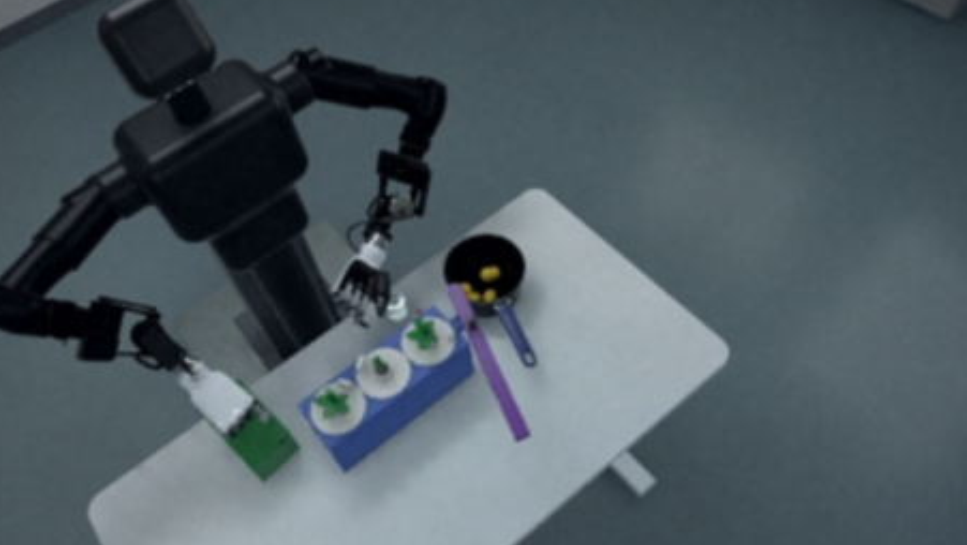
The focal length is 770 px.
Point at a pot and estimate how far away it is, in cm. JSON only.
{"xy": [487, 249], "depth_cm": 171.1}
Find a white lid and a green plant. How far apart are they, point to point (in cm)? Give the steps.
White lid: at (399, 363), depth ~ 146.5 cm
Green plant: at (348, 410), depth ~ 138.4 cm
Offset across the image ~ 11.6 cm
Depth offset = 146.5 - 138.4 = 8.1 cm
Straight-line distance = sqrt(offset across the image**2 + depth offset**2) = sqrt(11.6**2 + 8.1**2) = 14.1 cm
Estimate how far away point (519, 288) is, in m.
1.631
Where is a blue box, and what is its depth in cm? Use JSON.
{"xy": [436, 387], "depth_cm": 150.8}
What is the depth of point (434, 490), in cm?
145.4
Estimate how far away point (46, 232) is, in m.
1.305
